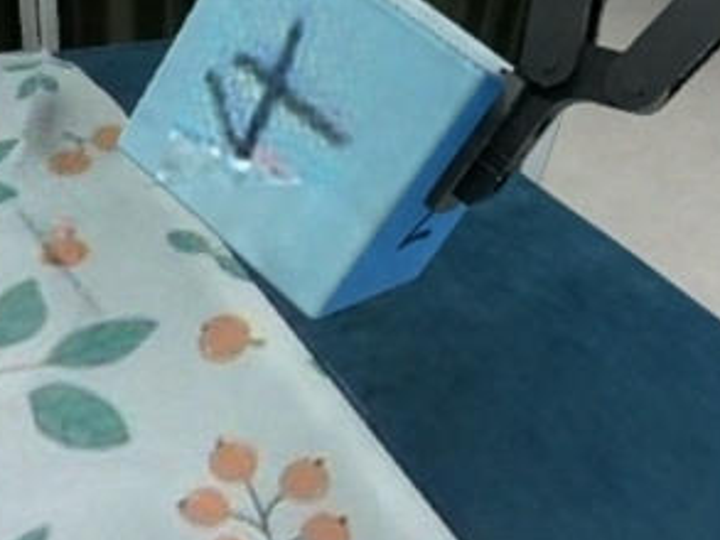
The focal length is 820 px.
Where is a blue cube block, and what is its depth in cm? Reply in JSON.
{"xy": [332, 123], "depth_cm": 18.0}
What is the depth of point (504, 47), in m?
0.945
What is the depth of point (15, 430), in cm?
30.8
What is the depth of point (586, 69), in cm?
18.1
